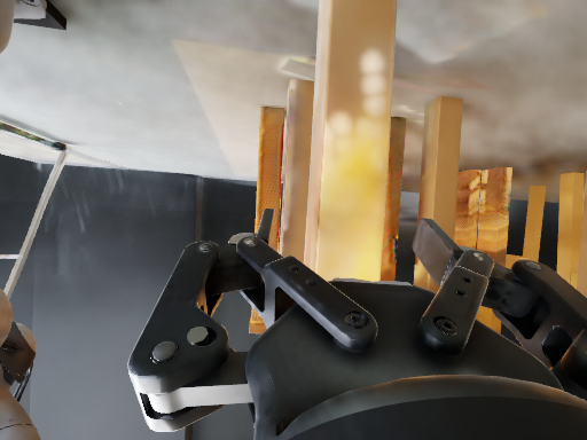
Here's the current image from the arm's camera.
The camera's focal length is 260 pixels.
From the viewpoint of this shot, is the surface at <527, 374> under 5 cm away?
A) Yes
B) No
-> B)
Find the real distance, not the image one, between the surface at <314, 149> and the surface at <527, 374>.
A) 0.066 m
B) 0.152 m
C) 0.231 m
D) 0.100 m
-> B)
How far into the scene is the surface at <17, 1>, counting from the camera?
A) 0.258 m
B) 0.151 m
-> A)
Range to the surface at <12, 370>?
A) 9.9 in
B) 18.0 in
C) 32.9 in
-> B)
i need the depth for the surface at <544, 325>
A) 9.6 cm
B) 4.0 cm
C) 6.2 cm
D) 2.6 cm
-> A)
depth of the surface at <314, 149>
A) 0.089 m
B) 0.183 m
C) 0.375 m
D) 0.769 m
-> B)
